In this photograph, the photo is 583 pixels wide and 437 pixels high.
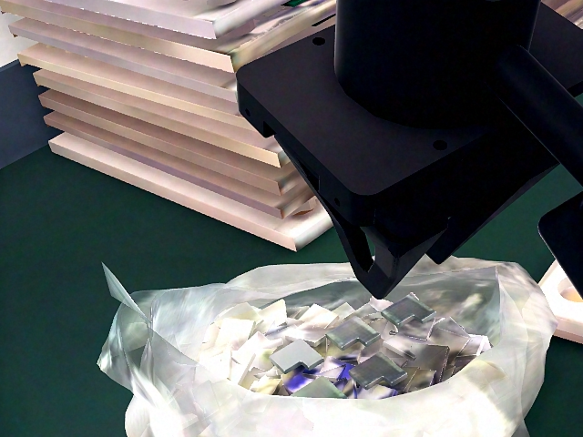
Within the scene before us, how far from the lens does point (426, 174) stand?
9.89 inches

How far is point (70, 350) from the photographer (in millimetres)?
507

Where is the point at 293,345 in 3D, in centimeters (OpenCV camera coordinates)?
(0.1, 6.0, 43.0)

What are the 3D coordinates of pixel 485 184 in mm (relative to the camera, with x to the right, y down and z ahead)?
(59, -10, 276)

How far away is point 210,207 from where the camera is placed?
0.588 m

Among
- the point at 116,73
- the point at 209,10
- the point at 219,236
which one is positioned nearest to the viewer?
the point at 209,10

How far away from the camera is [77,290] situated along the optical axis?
1.826ft

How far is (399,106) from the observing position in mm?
254

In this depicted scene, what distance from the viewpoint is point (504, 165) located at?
277 mm

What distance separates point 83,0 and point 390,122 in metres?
0.369

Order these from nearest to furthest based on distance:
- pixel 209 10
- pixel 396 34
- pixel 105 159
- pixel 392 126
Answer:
pixel 396 34
pixel 392 126
pixel 209 10
pixel 105 159

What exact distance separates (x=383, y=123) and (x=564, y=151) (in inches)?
2.06

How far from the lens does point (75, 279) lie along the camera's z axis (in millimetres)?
568

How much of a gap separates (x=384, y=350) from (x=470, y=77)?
0.206 metres

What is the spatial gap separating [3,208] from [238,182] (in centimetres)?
20.5

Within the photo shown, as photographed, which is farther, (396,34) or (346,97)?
(346,97)

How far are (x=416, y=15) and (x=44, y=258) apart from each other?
423 millimetres

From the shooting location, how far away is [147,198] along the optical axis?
63.6 cm

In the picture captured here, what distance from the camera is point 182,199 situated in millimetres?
612

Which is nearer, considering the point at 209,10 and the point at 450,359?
the point at 450,359

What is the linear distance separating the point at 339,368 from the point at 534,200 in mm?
183

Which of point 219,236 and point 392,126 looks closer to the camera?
point 392,126

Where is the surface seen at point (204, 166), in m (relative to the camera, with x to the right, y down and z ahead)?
(-0.055, -0.033, 0.578)
